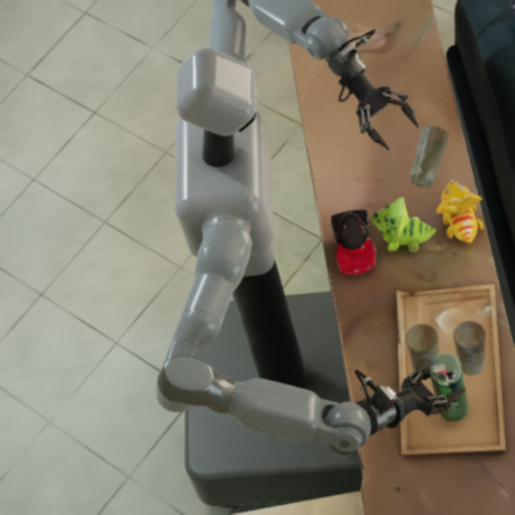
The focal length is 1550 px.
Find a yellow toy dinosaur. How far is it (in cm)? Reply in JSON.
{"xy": [459, 204], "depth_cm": 364.5}
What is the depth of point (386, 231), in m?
3.682
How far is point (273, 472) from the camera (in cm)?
424.8
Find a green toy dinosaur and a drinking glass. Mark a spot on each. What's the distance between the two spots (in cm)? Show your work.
Green toy dinosaur: at (396, 230), depth ≈ 365.4 cm
Drinking glass: at (474, 359), depth ≈ 345.2 cm
Offset across the image ≈ 32.6 cm
Depth offset = 365.4 − 345.2 = 20.2 cm
Total distance = √(offset across the image² + depth offset²) = √(32.6² + 20.2²) = 38.4 cm
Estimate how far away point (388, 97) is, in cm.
353.5
